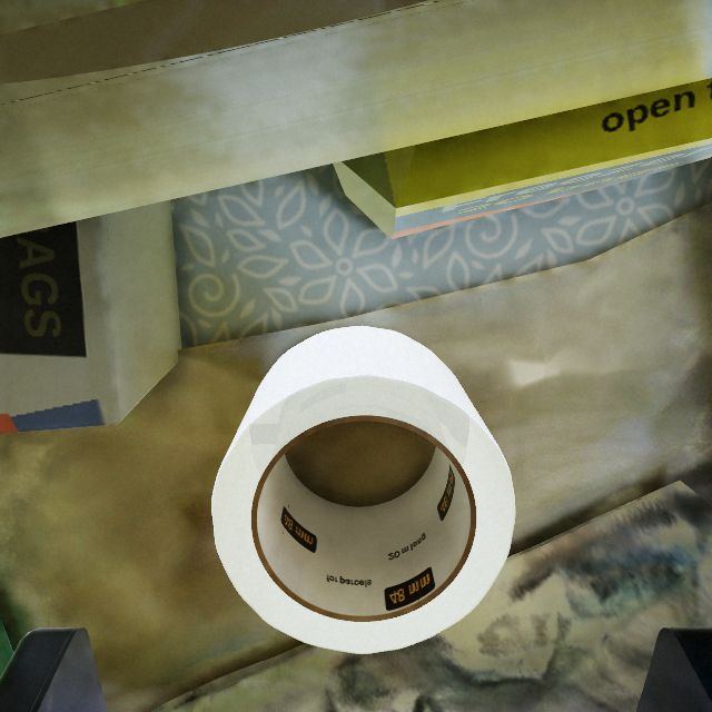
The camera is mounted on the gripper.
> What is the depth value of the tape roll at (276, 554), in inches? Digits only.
5.2
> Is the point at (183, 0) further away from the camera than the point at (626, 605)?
no
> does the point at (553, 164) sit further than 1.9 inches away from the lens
yes
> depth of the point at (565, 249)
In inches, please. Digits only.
6.6
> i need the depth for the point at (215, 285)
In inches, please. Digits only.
6.6
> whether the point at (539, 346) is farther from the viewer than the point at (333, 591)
yes
